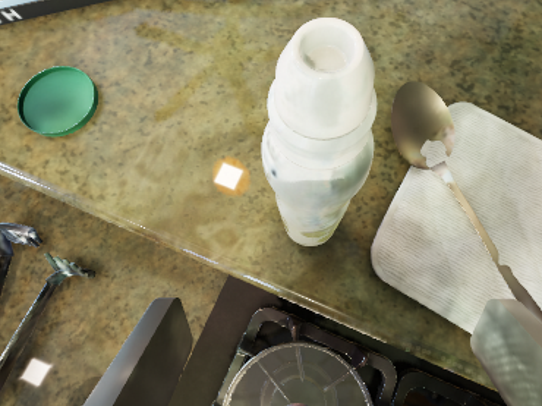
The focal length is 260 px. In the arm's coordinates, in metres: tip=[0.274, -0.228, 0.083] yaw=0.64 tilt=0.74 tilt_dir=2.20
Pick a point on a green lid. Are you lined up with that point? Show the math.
Green lid: pixel (38, 103)
Going straight down, the gripper lands at: (309, 285)
Gap right in the picture ≈ -0.307 m
Gap up in the picture ≈ 0.202 m
Picture right, in the arm's axes = (cos(yaw), sin(yaw)) = (cos(0.64), sin(0.64)) = (0.802, 0.597)
Picture up, in the arm's axes = (-sin(yaw), cos(yaw)) = (-0.597, 0.802)
Move = gap right × picture right + gap up × picture up = -0.307 × (0.802, 0.597) + 0.202 × (-0.597, 0.802) = (-0.367, -0.021) m
New position = tip + move = (0.274, -0.228) + (-0.367, -0.021) = (-0.093, -0.249) m
Distance to move = √((-0.367)² + (-0.021)²) = 0.368 m
Lined up (within 0.02 m)? 0.368 ≥ 0.02, so no
